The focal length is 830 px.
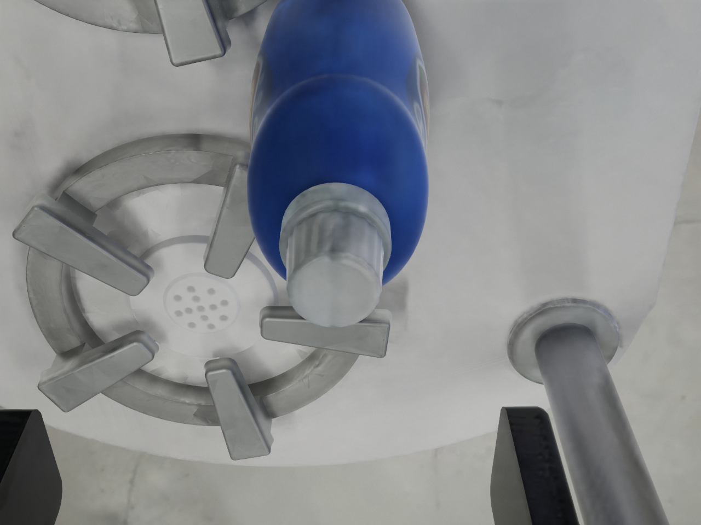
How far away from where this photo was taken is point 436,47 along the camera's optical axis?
271mm

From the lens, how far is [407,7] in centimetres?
26.4

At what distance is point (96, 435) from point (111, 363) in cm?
7.3

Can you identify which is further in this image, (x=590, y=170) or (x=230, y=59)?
(x=590, y=170)

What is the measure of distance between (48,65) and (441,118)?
0.13 metres

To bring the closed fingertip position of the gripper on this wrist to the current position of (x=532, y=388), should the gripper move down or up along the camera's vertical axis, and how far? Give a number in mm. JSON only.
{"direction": "down", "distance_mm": 29}

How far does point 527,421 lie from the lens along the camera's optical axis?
12.3cm

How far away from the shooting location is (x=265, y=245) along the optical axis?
7.83 inches

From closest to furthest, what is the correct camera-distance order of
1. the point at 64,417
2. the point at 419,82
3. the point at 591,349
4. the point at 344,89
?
the point at 344,89
the point at 419,82
the point at 591,349
the point at 64,417

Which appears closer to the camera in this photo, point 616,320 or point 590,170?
point 590,170

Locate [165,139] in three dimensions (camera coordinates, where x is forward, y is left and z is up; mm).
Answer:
(286, 64, 42)

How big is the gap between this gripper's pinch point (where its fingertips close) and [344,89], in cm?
8.1

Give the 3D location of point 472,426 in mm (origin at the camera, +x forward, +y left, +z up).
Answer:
(368, -54, -72)

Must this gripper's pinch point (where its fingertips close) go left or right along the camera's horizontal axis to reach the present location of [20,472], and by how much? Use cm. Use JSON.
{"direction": "left", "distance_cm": 3.5}

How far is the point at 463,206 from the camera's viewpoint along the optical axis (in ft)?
1.00

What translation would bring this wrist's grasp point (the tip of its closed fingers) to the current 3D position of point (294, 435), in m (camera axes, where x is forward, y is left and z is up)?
(0.232, 0.012, -0.052)

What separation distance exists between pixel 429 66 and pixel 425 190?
0.303ft

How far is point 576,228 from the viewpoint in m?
0.31

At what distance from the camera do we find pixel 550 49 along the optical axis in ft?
0.89

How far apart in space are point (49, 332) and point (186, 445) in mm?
87

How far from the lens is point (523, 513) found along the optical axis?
113 millimetres

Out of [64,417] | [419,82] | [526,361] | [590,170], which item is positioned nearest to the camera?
[419,82]

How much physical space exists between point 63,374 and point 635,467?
0.21m

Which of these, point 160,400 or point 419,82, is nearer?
point 419,82

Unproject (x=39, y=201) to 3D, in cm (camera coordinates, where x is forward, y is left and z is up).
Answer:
(27.7, 10.4, 2.0)

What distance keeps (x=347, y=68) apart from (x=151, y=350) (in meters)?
0.16

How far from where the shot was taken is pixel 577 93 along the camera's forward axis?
0.918 ft
